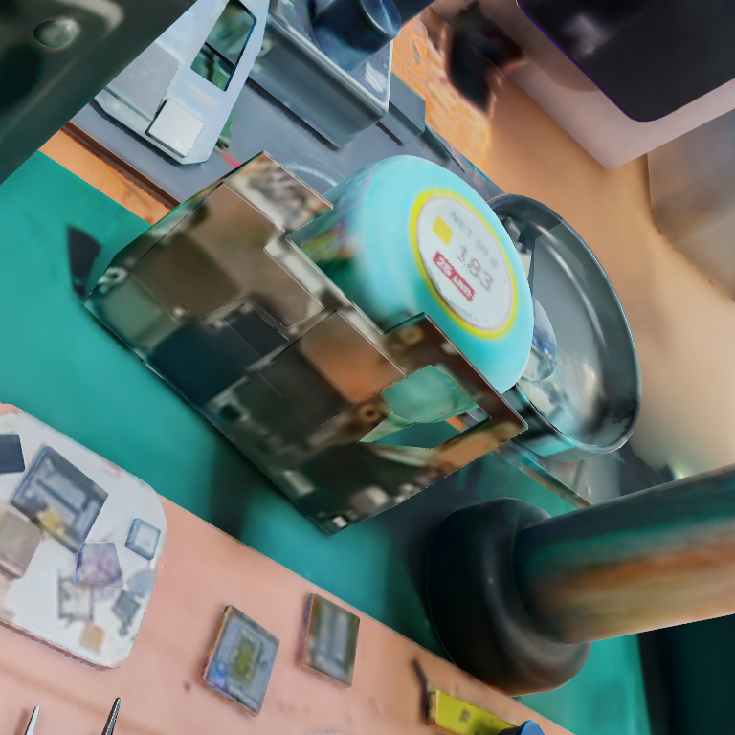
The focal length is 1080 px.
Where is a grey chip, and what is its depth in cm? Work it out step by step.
Location: (324, 650)
Edges: (324, 678), (335, 604)
Span in pixels = √((335 − 324)² + (678 − 604)²) = 75 px
True span ≈ 1.3 cm
Distance from the camera = focal length × true span / span in pixels = 1080 × 1.3 / 75 = 18.7 cm
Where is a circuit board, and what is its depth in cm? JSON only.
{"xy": [208, 265], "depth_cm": 17.3}
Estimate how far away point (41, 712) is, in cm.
14.9
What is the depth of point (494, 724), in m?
0.206
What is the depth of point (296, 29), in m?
0.225
